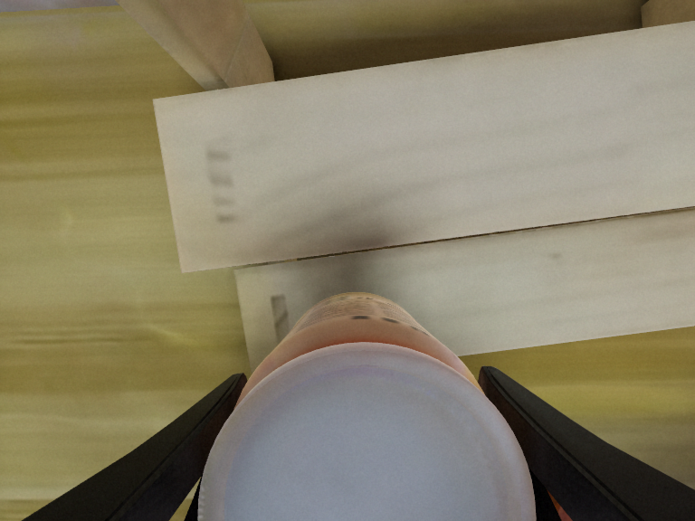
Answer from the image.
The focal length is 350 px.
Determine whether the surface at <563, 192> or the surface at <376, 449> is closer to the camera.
The surface at <376, 449> sits closer.

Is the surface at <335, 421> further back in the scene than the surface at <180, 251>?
No

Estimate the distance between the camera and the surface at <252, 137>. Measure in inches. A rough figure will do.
The surface at <252, 137> sits about 5 inches away.

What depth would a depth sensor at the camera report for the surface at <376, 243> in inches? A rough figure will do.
It's roughly 5 inches from the lens.

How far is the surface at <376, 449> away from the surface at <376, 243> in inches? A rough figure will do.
It's about 3 inches.

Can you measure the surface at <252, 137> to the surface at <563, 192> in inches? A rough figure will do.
That's roughly 5 inches.

